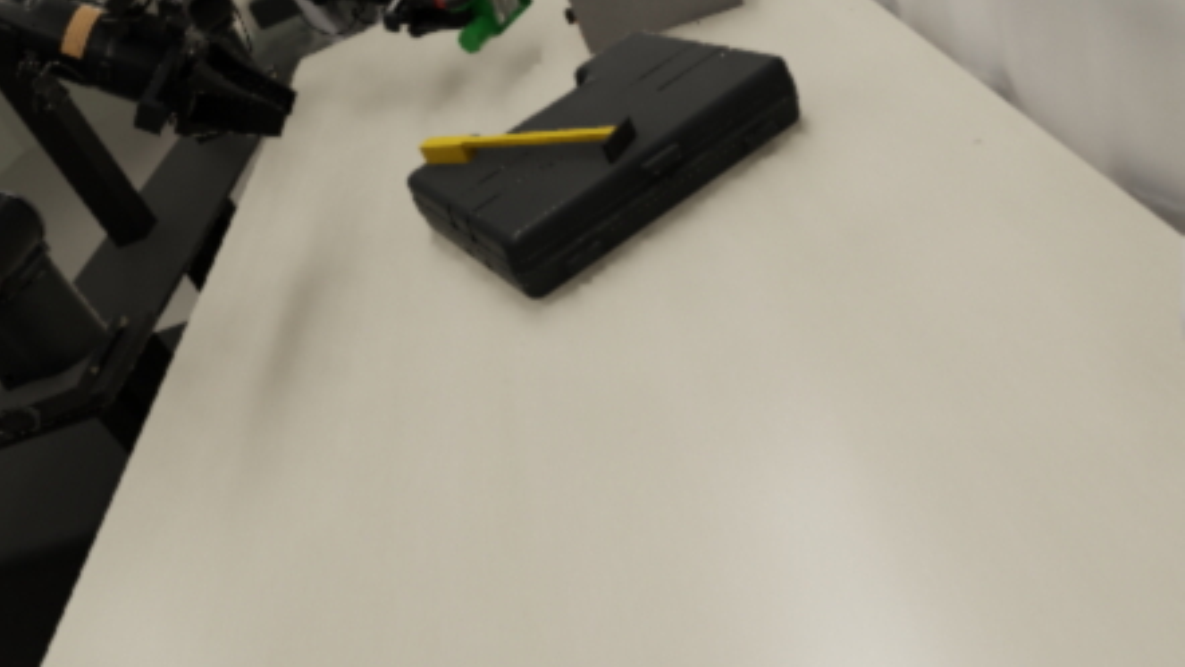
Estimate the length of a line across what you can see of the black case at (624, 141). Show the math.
Real size ≈ 27.8 cm
Endpoints: (458, 247), (763, 53)
Size in pixels = √((763 - 458)² + (247 - 53)²) = 361 px
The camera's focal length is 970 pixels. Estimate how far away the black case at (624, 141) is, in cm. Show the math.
Distance = focal length · real size / size in pixels = 970 · 27.8 / 361 = 74.7 cm
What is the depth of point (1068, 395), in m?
0.46
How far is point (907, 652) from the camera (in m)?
0.39
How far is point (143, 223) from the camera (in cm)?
113.8
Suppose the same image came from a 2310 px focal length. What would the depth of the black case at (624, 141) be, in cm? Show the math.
Distance = focal length · real size / size in pixels = 2310 · 27.8 / 361 = 177.9 cm
